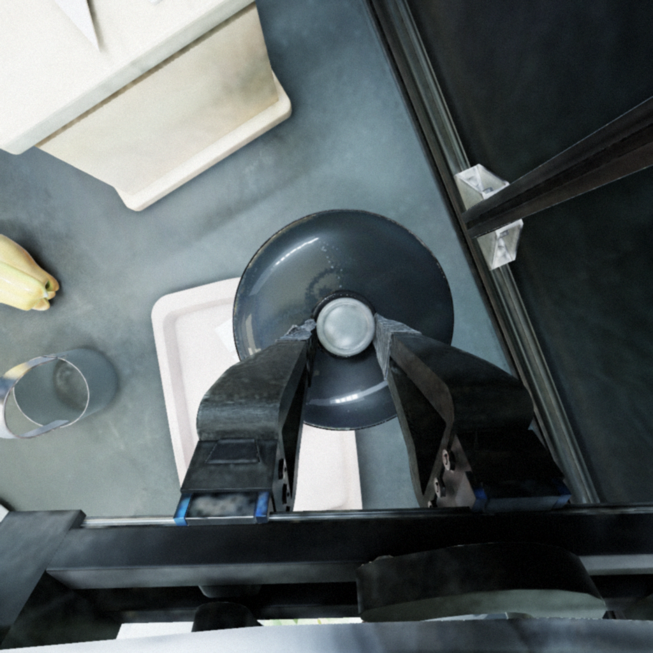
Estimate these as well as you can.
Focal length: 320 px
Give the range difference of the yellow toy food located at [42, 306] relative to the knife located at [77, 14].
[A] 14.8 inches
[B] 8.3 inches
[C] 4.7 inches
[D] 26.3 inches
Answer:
[C] 4.7 inches
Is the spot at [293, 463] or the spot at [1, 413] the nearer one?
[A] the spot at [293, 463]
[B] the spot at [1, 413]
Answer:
[A] the spot at [293, 463]
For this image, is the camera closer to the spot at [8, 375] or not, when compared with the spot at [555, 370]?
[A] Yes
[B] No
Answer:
[A] Yes
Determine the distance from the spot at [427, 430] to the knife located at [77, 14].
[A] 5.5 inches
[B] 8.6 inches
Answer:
[B] 8.6 inches
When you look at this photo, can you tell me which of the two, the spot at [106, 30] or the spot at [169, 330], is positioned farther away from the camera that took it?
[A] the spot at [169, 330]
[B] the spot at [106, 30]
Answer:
[A] the spot at [169, 330]
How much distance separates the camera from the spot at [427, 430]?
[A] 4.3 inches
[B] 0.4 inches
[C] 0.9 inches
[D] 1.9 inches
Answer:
[A] 4.3 inches
